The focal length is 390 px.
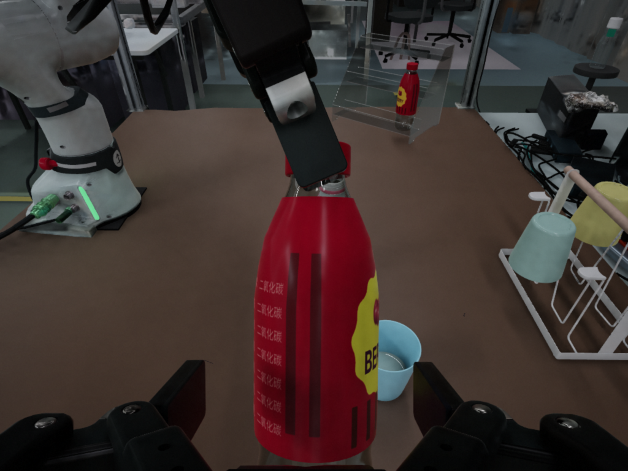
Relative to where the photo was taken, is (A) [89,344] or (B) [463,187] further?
(B) [463,187]

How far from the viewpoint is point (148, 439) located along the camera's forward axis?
0.270 ft

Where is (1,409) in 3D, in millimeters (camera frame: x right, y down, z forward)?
(-400, 223, 496)

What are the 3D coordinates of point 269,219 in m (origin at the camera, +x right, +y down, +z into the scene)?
(-0.095, -0.033, 0.825)

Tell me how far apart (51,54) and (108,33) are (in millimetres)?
106

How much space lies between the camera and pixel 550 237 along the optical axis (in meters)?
0.535

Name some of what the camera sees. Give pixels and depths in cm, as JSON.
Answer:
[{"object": "white cup rack", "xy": [562, 195], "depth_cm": 64.5}, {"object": "light green cup", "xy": [535, 262], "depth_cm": 56.1}, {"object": "clear acrylic stand", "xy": [351, 99], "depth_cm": 129.2}, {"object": "power supply", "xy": [600, 136], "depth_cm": 107.5}, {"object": "black box", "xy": [567, 107], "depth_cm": 102.9}]

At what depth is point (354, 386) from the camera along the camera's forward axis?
0.158m

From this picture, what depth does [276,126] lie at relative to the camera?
157 millimetres

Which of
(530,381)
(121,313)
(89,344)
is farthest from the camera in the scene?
(121,313)

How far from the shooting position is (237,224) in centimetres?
81.3

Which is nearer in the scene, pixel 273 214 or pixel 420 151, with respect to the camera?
pixel 273 214

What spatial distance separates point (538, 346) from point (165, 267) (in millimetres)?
626

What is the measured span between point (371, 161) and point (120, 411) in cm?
98.8

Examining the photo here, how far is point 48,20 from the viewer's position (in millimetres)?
614

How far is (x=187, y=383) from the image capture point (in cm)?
12.8

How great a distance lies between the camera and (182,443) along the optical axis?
0.081 metres

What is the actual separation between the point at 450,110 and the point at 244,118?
704 mm
